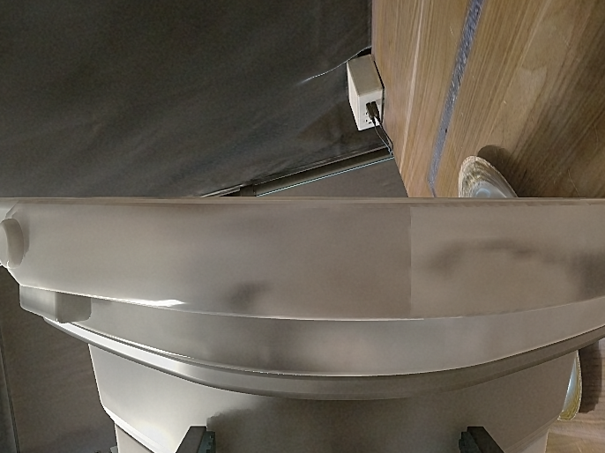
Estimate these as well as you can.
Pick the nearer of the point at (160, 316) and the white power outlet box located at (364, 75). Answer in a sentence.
Of the point at (160, 316) and the white power outlet box located at (364, 75), the shallower in depth is the point at (160, 316).
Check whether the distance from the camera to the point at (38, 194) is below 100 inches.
yes
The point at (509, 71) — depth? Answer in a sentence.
The distance between the lens and the point at (509, 71) is 18.7 inches.
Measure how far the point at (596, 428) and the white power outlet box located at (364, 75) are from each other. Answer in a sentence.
The white power outlet box located at (364, 75) lies at a distance from the point at (596, 428) of about 26.1 inches.
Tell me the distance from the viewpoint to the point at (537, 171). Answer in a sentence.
Seen from the camera, the point at (537, 171) lies at a depth of 19.0 inches.
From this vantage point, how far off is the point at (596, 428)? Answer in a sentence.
The point at (596, 428) appears at a camera distance of 20.9 inches.
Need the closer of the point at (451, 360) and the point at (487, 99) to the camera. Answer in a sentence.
Depth-wise, of the point at (451, 360) and the point at (487, 99), the nearer is the point at (451, 360).
